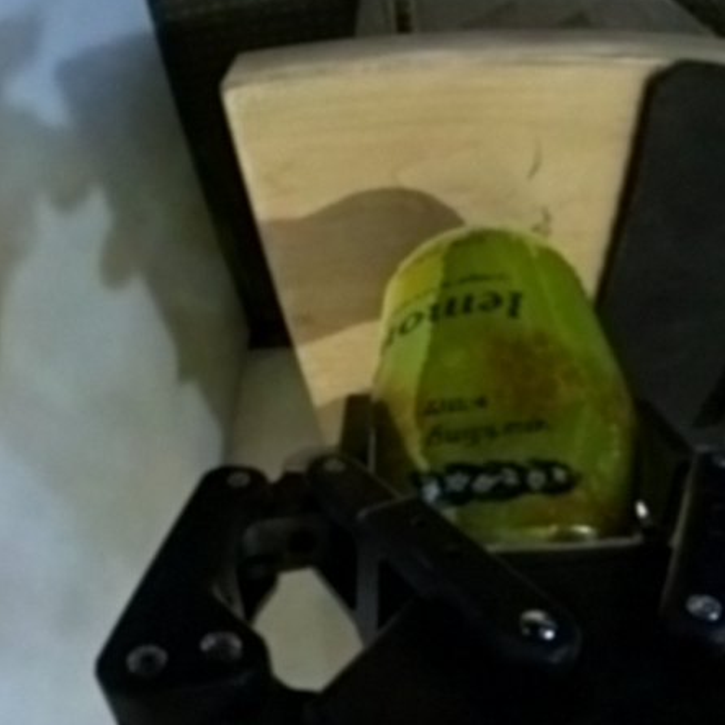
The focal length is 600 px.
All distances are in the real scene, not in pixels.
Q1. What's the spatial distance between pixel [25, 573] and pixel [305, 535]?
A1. around 528 mm

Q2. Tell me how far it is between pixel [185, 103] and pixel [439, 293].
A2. around 961 mm

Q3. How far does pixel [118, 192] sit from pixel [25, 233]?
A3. around 221 mm

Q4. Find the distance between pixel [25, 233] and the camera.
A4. around 547 mm

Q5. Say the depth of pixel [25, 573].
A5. around 501 mm

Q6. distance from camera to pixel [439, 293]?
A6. around 166 mm

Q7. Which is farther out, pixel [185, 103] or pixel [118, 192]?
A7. pixel [185, 103]

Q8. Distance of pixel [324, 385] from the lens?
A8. around 306 mm

